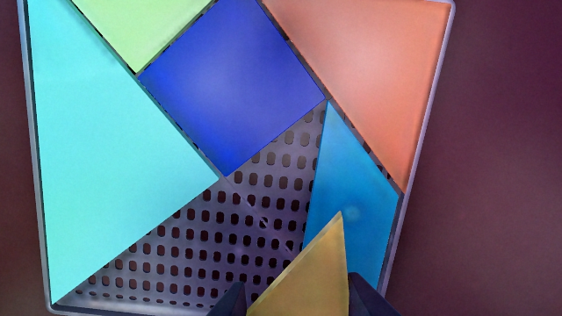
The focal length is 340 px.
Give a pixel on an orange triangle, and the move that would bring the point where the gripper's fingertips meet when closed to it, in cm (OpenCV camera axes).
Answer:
[360,48], offset (2.2, -8.1, 0.8)

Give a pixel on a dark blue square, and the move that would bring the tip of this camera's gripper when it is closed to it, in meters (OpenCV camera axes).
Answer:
(219,73), offset (-0.027, -0.073, 0.011)

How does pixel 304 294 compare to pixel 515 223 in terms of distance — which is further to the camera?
pixel 515 223

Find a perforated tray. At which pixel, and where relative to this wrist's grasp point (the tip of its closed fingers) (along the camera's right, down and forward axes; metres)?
(75,301), offset (-0.097, 0.022, 0.045)

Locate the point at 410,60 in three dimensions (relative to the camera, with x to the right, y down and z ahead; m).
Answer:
(0.045, -0.034, 0.117)

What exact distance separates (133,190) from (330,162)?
0.08m

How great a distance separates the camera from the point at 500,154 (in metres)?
0.13

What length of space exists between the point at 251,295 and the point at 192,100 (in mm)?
90

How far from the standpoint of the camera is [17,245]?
0.15m

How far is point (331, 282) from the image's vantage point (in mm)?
102

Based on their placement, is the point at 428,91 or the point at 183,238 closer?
the point at 428,91

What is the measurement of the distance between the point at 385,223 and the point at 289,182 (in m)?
0.04

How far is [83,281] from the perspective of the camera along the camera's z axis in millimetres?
150

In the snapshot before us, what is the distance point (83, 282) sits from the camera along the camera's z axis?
0.493 feet

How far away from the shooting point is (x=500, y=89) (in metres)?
0.12

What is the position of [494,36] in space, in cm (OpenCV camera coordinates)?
(7.6, -4.3, 12.0)

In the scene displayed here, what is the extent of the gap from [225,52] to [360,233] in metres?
0.09

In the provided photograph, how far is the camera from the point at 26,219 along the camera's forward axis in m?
0.14

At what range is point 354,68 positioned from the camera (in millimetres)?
119

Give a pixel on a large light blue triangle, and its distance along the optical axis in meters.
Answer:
[99, 134], 0.127 meters

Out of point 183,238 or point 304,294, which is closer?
point 304,294
